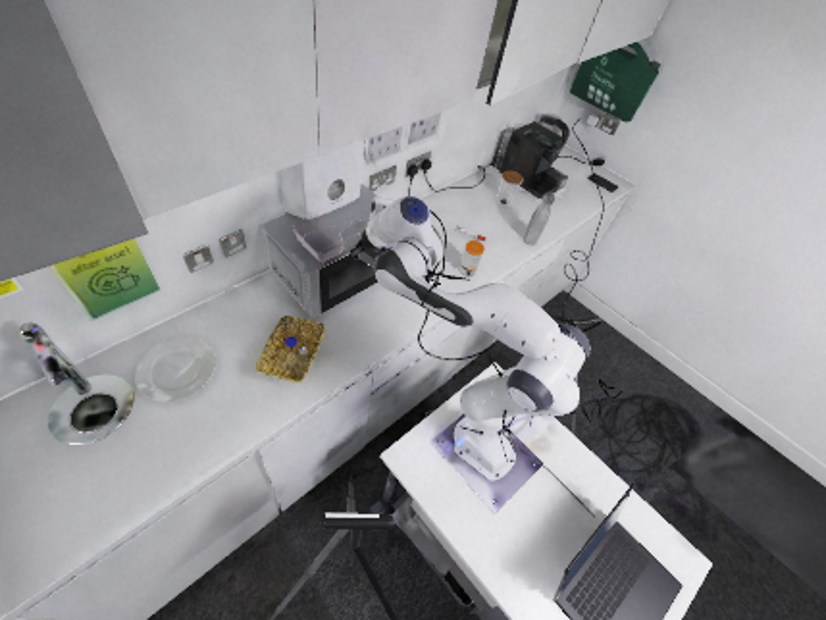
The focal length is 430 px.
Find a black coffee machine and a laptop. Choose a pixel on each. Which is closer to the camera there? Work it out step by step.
Black coffee machine: at (532, 155), depth ≈ 208.7 cm
Laptop: at (626, 597), depth ≈ 124.8 cm
Compare the depths: 124.8 < 208.7
Closer to the camera: laptop
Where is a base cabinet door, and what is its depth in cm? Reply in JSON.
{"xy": [305, 439], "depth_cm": 150.3}
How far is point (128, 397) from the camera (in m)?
1.311
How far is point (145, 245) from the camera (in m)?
1.273
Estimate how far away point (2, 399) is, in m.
1.275
